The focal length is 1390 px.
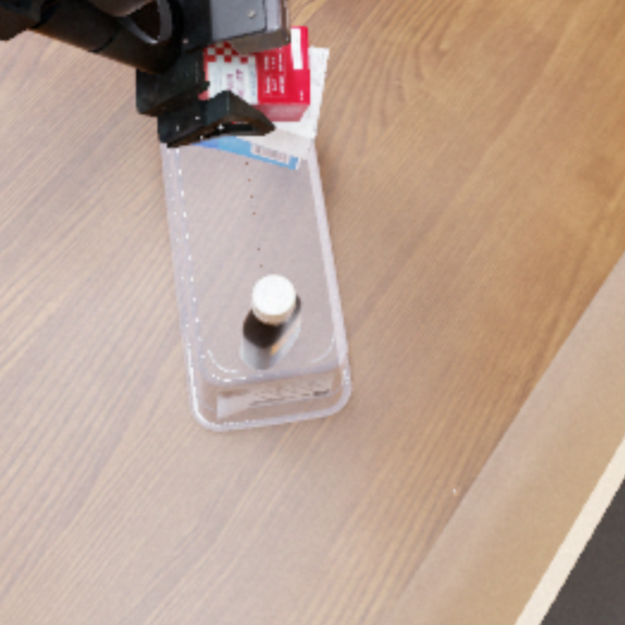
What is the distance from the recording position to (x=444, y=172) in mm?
1256

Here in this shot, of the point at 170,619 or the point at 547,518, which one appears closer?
the point at 547,518

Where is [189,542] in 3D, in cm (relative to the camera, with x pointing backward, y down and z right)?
(-114.5, 18.0, -9.5)

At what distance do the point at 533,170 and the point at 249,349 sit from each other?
364mm

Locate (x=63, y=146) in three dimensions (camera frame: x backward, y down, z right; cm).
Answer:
(-124.6, -14.7, -21.8)

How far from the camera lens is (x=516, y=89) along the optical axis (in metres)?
1.287

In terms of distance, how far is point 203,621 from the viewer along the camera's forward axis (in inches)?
44.38

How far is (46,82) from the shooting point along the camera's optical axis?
1265mm

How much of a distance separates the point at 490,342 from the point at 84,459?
35.0 centimetres

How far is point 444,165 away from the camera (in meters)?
1.258

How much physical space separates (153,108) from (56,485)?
1.087 ft

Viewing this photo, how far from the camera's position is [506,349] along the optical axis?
120.6 centimetres

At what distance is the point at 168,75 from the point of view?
0.996 m

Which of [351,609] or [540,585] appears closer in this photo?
[540,585]

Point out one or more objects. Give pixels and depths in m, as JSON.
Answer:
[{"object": "dark bottle", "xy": [261, 337], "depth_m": 1.020}]

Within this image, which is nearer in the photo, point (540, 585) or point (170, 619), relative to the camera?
point (540, 585)

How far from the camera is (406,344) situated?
1204 mm

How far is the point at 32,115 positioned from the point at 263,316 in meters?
0.382
